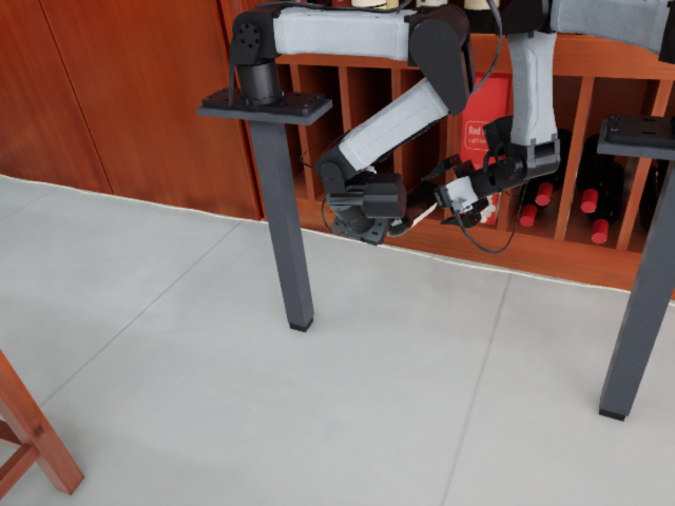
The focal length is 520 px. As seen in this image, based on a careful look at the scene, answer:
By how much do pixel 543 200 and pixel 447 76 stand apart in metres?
0.502

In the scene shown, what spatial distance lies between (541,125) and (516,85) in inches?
3.12

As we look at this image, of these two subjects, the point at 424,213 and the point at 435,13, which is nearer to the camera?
the point at 435,13

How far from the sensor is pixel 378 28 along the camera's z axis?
692mm

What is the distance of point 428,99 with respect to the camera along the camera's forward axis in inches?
28.16

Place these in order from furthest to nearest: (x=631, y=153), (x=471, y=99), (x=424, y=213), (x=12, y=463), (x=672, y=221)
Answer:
1. (x=424, y=213)
2. (x=471, y=99)
3. (x=12, y=463)
4. (x=672, y=221)
5. (x=631, y=153)

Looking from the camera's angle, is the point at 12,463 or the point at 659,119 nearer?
the point at 659,119

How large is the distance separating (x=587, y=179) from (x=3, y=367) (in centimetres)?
108.6

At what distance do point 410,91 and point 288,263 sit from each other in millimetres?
411

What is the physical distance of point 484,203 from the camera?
105.4 cm

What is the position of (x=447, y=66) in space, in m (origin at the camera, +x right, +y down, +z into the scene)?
(0.141, -0.238, 0.669)

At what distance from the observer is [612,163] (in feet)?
3.747

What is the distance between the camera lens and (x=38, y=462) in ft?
2.625

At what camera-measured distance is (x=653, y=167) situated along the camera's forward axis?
1204mm

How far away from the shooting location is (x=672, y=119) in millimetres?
616

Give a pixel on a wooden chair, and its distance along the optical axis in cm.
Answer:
(65, 474), 82.3 cm

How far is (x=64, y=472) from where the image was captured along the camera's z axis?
0.821 meters

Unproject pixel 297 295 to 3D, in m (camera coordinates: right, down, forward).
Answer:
(-0.079, 0.085, 1.041)
